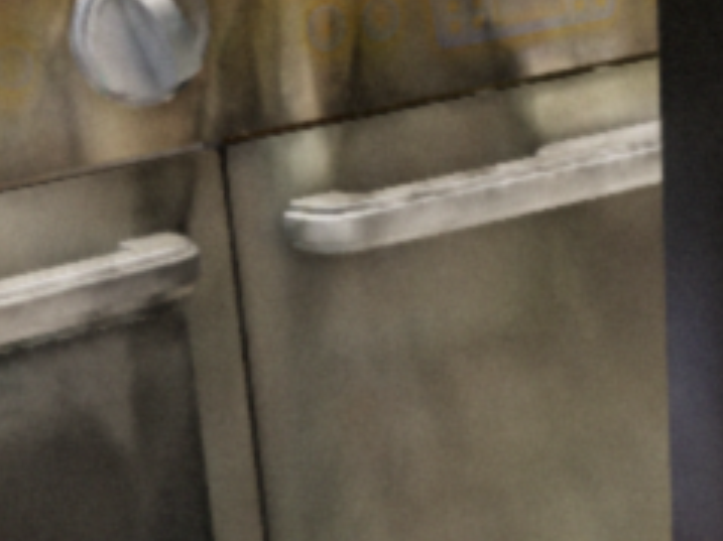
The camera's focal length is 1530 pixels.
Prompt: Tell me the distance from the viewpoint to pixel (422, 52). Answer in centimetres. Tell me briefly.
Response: In this image, the depth of pixel (422, 52) is roughly 65.6 cm.

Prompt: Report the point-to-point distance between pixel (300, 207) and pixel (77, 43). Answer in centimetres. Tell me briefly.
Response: The distance from pixel (300, 207) to pixel (77, 43) is 11.6 cm.

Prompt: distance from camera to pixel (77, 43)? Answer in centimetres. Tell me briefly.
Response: Measured from the camera, pixel (77, 43) is 56.2 cm away.

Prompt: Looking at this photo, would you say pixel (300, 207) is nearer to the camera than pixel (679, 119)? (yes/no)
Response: No.

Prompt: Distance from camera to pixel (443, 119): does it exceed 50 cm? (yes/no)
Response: Yes.

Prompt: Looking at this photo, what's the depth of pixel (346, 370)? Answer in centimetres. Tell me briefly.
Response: Measured from the camera, pixel (346, 370) is 65.8 cm away.

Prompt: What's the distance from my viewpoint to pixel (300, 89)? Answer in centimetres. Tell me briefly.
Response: The distance between the lens and pixel (300, 89) is 62.5 cm.

